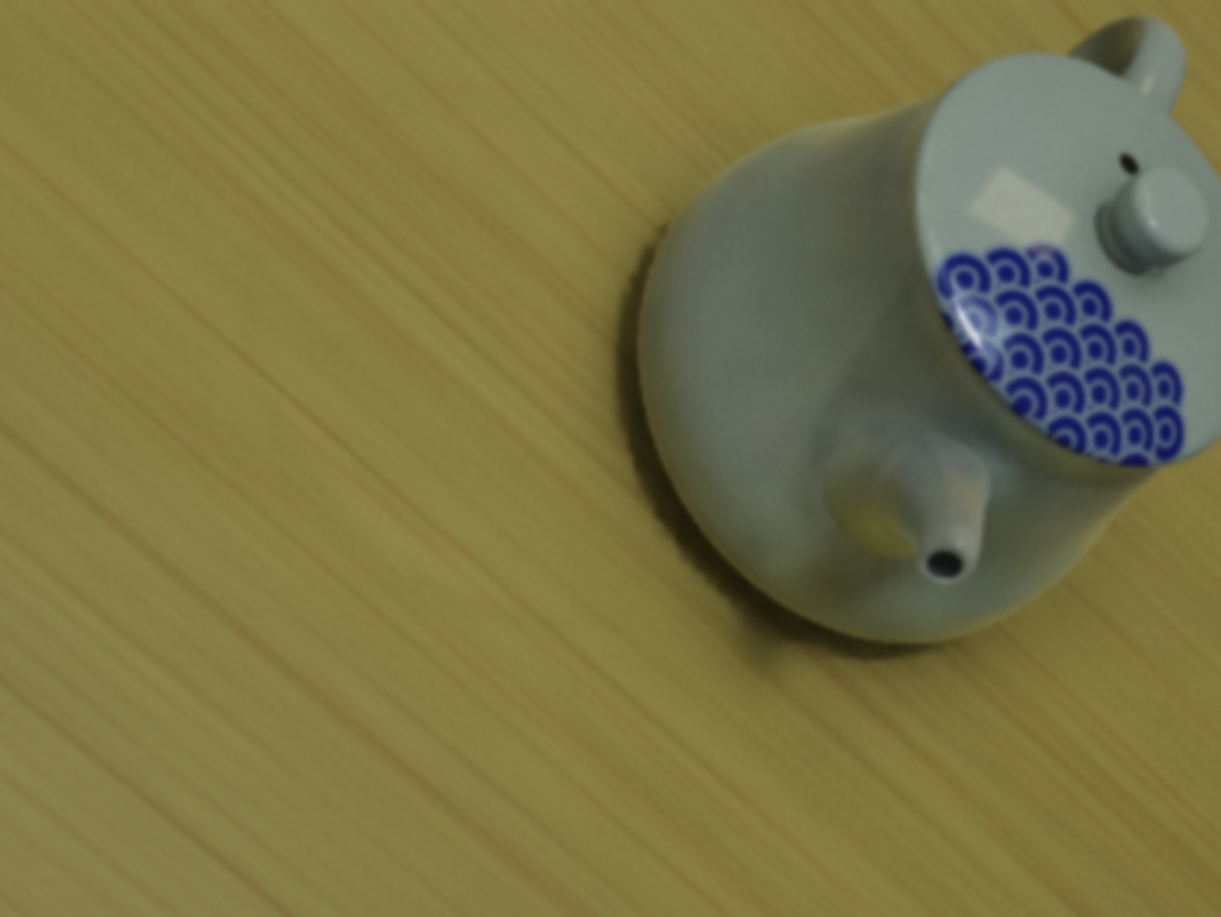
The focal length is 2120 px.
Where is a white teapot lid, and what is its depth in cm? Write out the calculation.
Position in the image: (1122, 287)
Endpoints: (988, 61), (1186, 459)
Span in pixels = √((1186 − 988)² + (459 − 61)²) = 445 px
Actual span ≈ 6.3 cm
Distance from the camera = focal length × actual span ÷ span in pixels = 2120 × 6.3 ÷ 445 = 30.0 cm
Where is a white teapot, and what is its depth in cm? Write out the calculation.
Position in the image: (809, 260)
Endpoints: (731, 165), (1001, 618)
Span in pixels = √((1001 − 731)² + (618 − 165)²) = 527 px
Actual span ≈ 8.1 cm
Distance from the camera = focal length × actual span ÷ span in pixels = 2120 × 8.1 ÷ 527 = 32.6 cm
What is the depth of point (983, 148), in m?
0.291
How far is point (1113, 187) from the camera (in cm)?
29.7
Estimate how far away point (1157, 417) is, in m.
0.294
